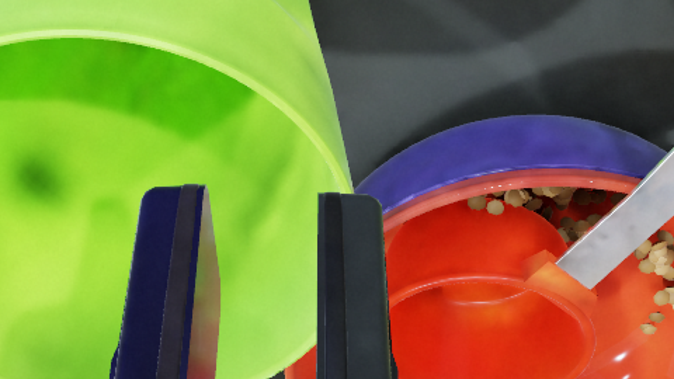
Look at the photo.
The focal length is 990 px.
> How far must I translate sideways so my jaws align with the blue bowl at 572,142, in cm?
7.2 centimetres to the right
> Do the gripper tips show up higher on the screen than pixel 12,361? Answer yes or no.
Yes
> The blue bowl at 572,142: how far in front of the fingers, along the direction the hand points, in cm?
10.8 centimetres
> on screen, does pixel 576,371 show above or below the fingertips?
Below
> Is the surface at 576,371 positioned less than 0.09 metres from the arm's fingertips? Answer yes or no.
No
